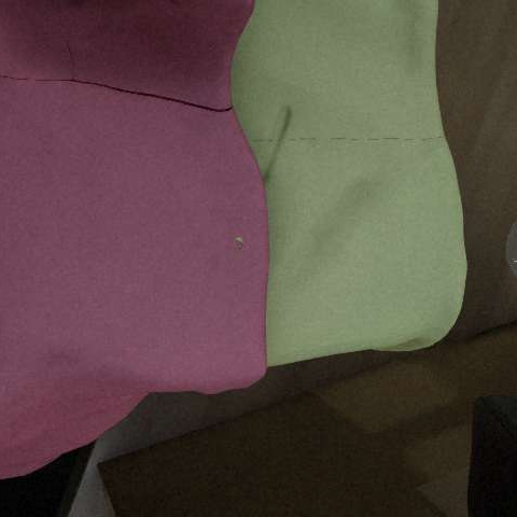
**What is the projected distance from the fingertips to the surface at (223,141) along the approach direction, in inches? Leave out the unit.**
2.7

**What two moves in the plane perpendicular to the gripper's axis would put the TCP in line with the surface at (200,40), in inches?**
left by 0.2, up by 2.9

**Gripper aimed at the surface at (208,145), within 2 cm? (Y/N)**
N

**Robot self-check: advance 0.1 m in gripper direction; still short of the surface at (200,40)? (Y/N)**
N

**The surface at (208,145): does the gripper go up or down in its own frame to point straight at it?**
up

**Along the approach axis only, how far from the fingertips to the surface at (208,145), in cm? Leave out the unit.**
6.8

